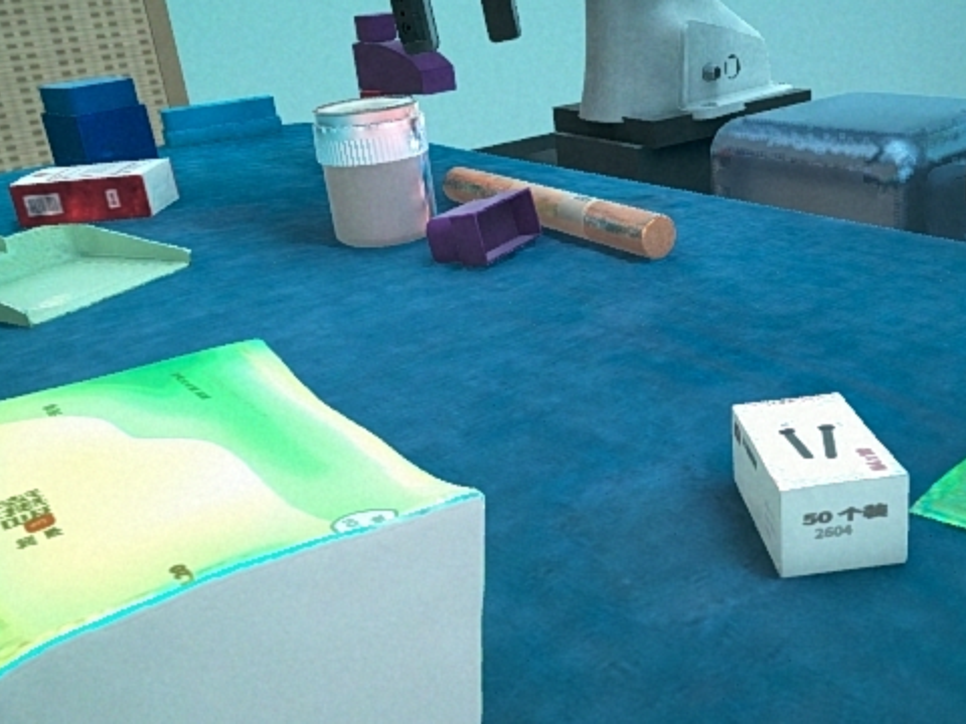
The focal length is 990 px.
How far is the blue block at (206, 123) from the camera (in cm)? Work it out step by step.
Physical span ≈ 12.3 cm
Endpoints: (163, 130), (275, 114)
Span in pixels = √((275 - 163)² + (130 - 114)²) = 113 px
Distance = focal length · physical span / span in pixels = 990 · 12.3 / 113 = 107.8 cm
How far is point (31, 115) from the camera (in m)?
1.43
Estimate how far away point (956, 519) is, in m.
0.30
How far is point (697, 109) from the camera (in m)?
0.92
